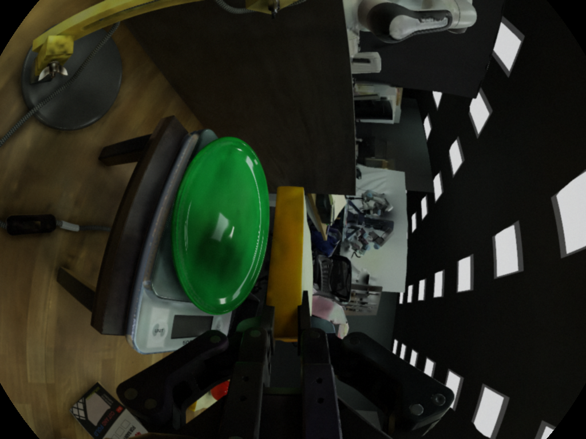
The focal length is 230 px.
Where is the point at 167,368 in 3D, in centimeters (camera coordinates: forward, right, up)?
(7.1, -5.1, -6.1)

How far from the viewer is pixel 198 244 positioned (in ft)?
0.581

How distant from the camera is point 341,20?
0.190 metres

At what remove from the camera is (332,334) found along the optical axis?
4.14 inches

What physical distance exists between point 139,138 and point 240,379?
9.21 inches

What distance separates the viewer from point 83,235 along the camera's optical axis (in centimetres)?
20.2

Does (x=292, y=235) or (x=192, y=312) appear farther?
(x=192, y=312)

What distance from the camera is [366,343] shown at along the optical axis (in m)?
0.090

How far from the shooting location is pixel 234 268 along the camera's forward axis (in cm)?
23.7

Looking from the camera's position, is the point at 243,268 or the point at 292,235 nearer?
the point at 292,235

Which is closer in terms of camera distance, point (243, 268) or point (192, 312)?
point (192, 312)

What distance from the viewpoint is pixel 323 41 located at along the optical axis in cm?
22.2

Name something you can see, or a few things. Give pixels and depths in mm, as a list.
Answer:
- inline cable switch [38, 225]: 129 mm
- green plate [221, 273]: 212 mm

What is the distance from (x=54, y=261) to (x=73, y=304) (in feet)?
0.198

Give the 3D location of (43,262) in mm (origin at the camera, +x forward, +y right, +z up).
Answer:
(145, -276, -47)

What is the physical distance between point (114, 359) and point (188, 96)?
44.4 cm

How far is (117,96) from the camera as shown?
0.720ft
